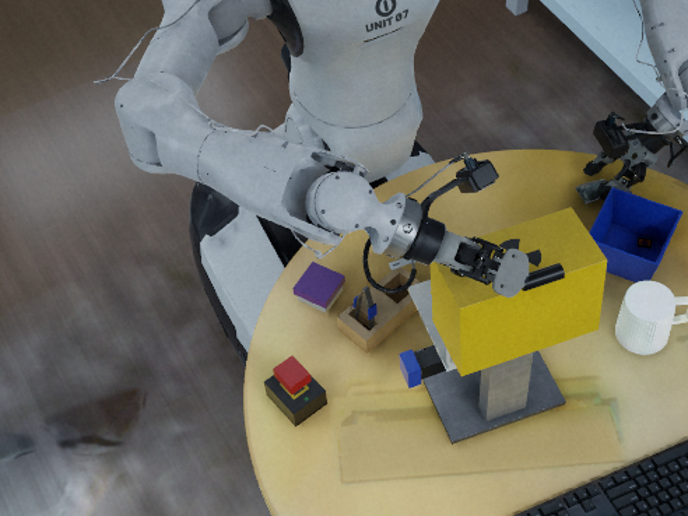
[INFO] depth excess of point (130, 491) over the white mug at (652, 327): 0.79 meters.
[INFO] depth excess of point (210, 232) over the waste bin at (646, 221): 0.61 meters.
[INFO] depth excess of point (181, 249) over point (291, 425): 1.18 meters.
